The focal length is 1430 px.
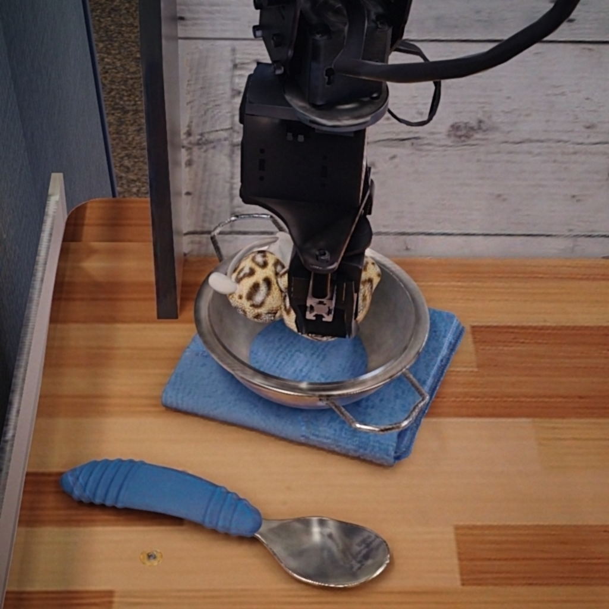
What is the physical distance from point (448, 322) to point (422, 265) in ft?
0.168

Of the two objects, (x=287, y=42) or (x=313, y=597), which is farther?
(x=313, y=597)

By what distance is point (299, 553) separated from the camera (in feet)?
1.785

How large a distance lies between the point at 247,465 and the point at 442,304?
0.134 m

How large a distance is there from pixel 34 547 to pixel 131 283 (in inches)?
6.21

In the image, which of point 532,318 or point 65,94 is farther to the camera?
point 65,94

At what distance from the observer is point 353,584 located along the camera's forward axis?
53.0cm

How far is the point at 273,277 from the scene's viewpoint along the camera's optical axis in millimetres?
586

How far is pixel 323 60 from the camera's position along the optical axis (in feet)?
1.629

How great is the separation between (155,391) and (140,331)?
39 millimetres

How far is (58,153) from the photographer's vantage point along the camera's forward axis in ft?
3.062

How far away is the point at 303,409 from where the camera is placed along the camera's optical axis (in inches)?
23.34

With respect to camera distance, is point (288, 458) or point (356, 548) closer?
point (356, 548)

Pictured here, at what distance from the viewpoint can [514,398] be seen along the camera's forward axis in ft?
2.020

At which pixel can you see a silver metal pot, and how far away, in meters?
[382, 340], 0.620 meters

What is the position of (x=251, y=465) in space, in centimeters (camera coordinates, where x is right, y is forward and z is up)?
(-2.1, 58.2, -6.6)

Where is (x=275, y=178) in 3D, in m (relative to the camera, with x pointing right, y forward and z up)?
(-0.011, 0.536, 0.047)

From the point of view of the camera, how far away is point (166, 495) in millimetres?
546

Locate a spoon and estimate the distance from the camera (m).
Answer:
(354,550), 0.547 m
